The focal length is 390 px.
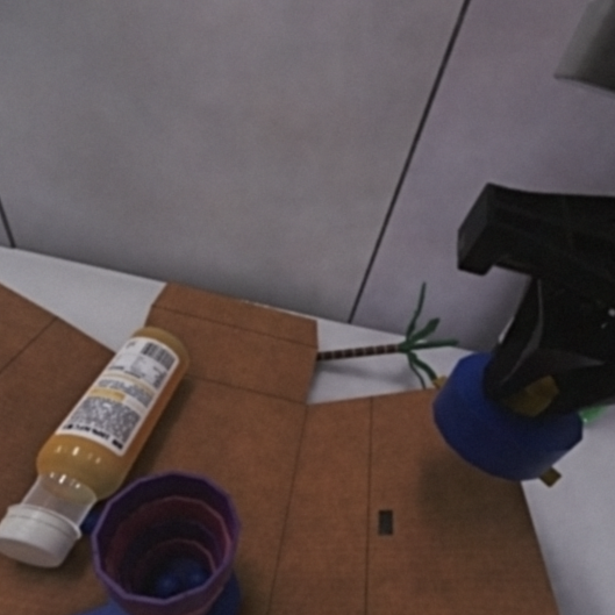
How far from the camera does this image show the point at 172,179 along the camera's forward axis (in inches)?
17.22

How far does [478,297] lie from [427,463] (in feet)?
0.865

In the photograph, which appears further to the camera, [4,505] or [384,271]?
[384,271]

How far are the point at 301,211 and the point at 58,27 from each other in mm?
235

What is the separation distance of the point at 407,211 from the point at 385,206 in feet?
0.075

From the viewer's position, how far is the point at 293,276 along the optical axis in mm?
478

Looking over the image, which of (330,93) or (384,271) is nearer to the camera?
(330,93)

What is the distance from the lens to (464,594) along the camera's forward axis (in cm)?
18.5

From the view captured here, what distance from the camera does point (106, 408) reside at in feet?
0.848

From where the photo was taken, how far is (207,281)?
19.40 inches

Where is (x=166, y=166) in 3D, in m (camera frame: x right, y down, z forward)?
(-0.134, -0.121, 0.432)

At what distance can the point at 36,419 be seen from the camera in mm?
284

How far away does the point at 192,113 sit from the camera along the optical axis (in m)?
0.407

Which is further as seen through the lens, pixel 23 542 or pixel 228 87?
pixel 228 87

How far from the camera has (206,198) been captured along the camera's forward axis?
44.3 cm

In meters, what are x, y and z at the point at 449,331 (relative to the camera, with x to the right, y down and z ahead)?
(0.183, 0.042, 0.503)

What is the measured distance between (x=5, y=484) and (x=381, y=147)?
403 millimetres
